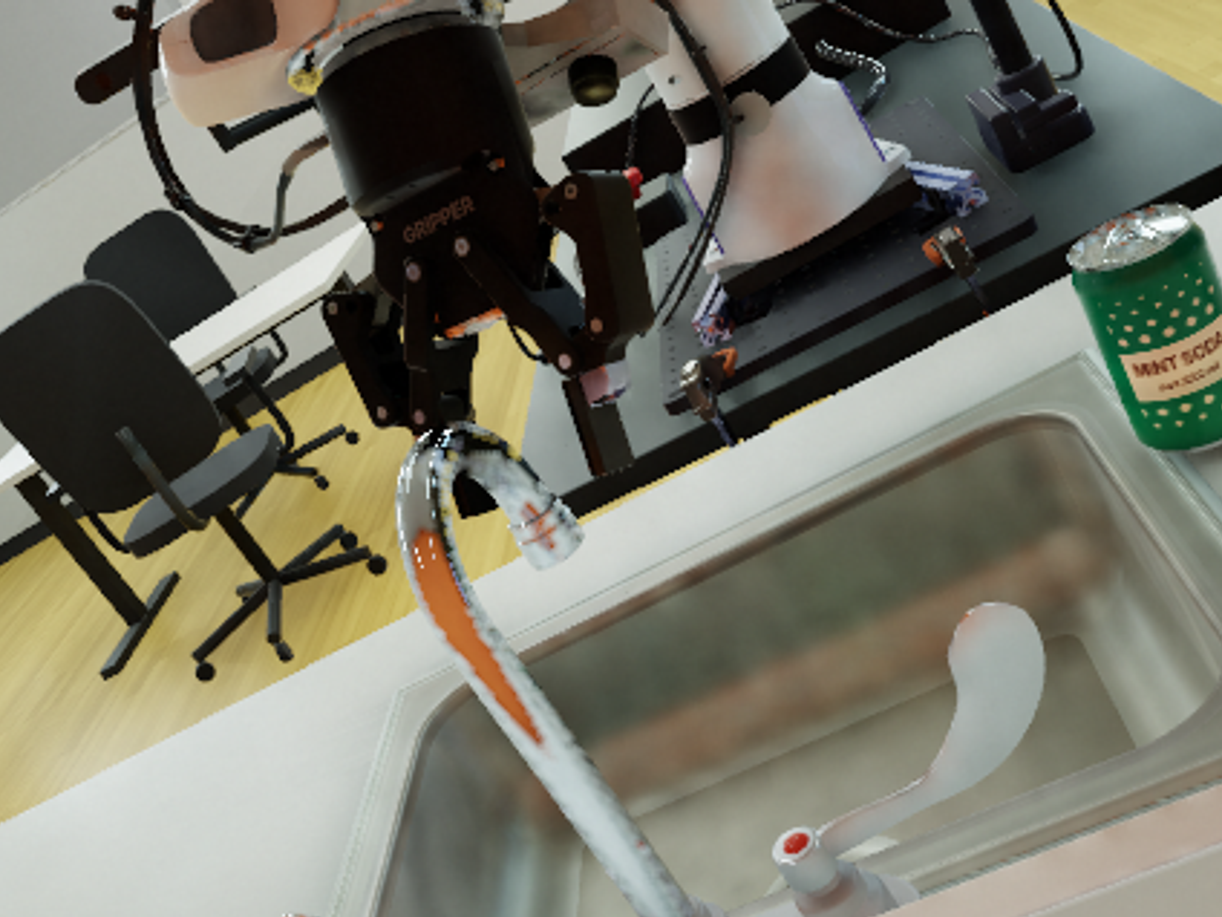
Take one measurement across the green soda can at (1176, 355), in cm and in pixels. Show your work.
Actual size ≈ 11.2 cm
Endpoints: (1121, 216), (1213, 446)
Size in pixels = √((1213 - 1121)² + (446 - 216)²) = 248 px
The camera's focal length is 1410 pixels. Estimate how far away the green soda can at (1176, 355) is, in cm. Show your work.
Distance = focal length × actual size / size in pixels = 1410 × 11.2 / 248 = 63.7 cm
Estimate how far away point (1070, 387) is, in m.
0.77
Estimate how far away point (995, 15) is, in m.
1.12
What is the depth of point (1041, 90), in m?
1.13
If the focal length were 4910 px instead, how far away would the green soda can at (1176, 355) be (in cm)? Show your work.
Distance = focal length × actual size / size in pixels = 4910 × 11.2 / 248 = 221.7 cm
